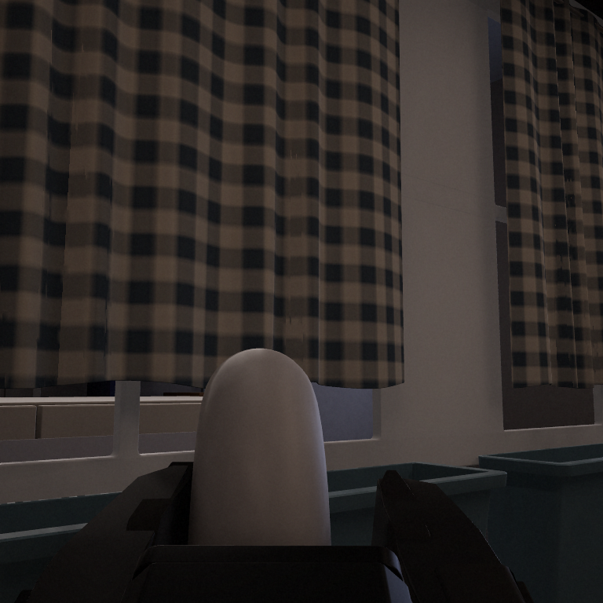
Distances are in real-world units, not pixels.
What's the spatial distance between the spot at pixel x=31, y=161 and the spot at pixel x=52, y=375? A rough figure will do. 7cm.
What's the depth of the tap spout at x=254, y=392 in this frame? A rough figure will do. 13cm.
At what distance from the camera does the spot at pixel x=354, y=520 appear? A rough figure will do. 25cm.
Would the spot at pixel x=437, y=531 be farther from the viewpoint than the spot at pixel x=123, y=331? No.
